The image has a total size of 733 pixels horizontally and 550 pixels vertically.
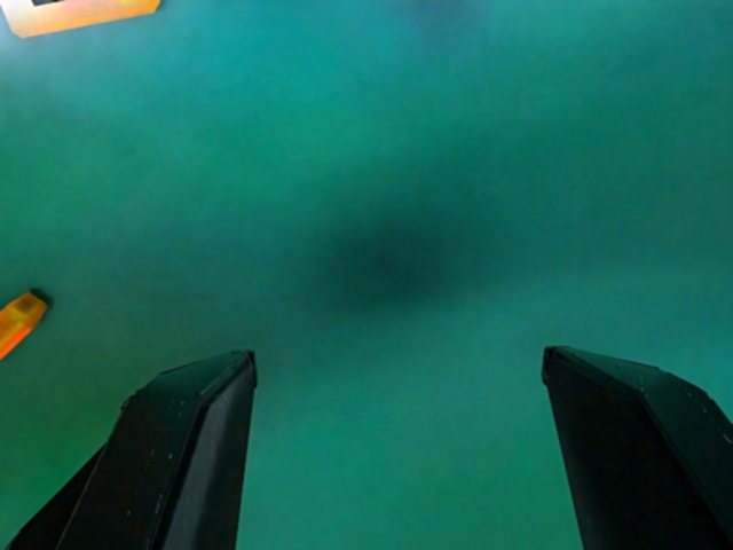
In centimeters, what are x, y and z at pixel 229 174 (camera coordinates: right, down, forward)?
(-2.2, -1.6, 11.4)

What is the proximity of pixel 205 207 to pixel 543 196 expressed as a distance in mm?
56

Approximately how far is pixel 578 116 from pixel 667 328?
0.049m

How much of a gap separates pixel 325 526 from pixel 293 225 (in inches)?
3.01

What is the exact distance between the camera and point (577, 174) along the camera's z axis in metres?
0.119

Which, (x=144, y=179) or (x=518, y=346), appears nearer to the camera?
(x=144, y=179)

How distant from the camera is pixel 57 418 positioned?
5.43 inches

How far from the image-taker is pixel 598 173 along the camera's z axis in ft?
0.392

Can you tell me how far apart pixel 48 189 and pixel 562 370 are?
83 millimetres

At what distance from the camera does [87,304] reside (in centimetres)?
12.5

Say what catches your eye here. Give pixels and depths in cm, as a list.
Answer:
- orange component (26, 305): 12.2 cm

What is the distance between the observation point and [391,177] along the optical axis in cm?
11.7

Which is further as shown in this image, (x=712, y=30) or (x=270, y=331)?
(x=270, y=331)

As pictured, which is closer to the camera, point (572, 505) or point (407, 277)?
point (407, 277)

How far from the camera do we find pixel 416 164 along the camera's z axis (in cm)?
11.6

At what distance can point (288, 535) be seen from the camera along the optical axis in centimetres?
16.1

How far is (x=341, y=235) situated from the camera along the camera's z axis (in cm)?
12.2

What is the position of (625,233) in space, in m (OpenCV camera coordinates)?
(0.046, -0.007, 0.126)
